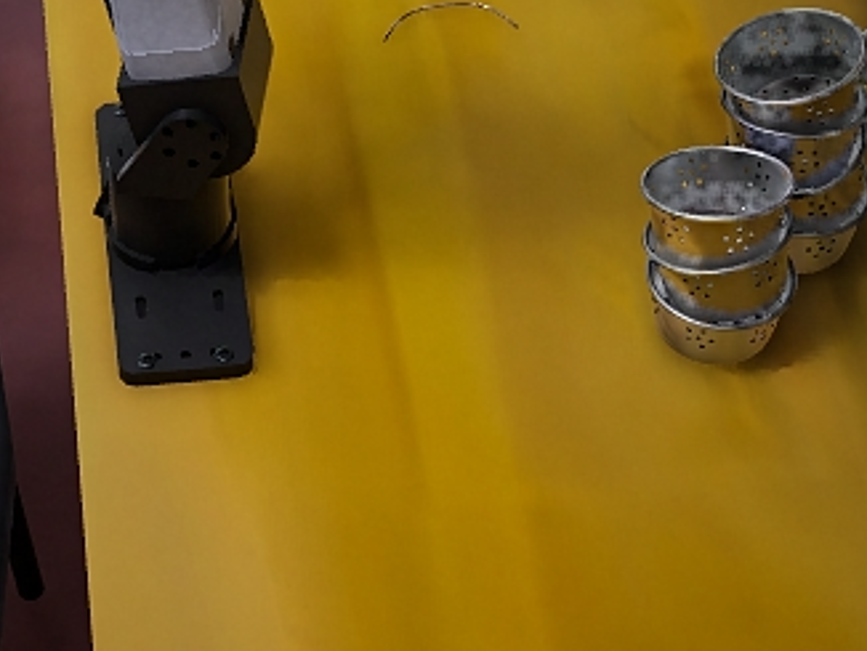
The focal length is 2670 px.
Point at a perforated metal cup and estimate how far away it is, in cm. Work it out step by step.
Position in the image: (807, 73)
Edge pixels: (713, 70), (858, 70)
Apparent span = 858 - 713 = 145 px
Real span: about 7.1 cm
Distance from the camera = focal length * real span / apparent span = 2670 * 7.1 / 145 = 130.7 cm
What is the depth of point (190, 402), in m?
1.345
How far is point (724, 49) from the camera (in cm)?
134.7
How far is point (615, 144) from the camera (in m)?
1.461
